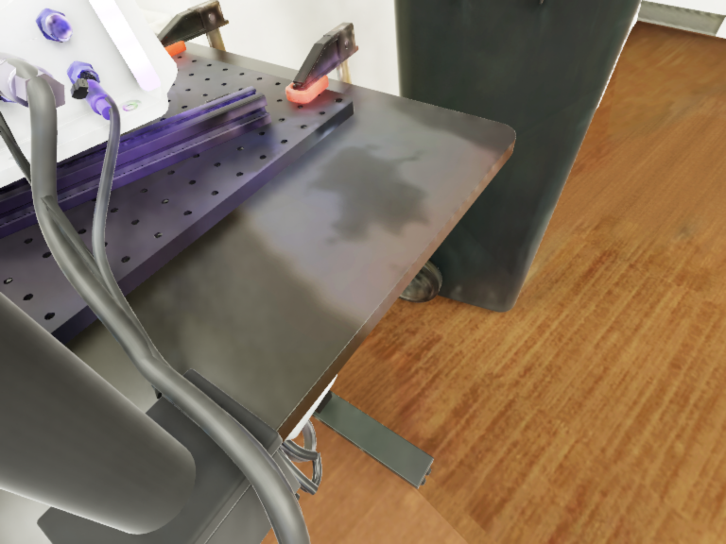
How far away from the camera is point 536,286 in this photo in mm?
1248

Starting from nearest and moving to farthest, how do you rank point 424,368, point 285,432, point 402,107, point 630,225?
point 285,432
point 402,107
point 424,368
point 630,225

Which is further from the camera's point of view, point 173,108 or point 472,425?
point 472,425

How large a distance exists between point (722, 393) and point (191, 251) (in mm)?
1264

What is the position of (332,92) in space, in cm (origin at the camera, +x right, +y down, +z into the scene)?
(-2.9, -17.0, 39.0)

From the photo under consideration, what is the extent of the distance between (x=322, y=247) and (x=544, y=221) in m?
0.771

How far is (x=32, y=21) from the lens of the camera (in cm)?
24.4

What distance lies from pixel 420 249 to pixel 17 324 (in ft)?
0.686

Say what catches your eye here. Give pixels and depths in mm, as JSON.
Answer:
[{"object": "clamp", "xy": [194, 16], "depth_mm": 484}]

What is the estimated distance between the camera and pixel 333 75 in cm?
129.3

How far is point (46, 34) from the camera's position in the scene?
0.250 m

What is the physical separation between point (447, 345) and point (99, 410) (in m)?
1.079

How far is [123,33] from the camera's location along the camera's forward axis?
0.275 m

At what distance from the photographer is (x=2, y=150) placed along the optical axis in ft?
0.862

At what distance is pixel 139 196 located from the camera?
0.998ft

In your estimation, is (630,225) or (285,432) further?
(630,225)

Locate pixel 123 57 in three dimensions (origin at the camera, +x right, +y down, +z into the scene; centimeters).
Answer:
(-16.5, -14.8, 28.5)

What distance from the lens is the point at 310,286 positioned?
0.253 meters
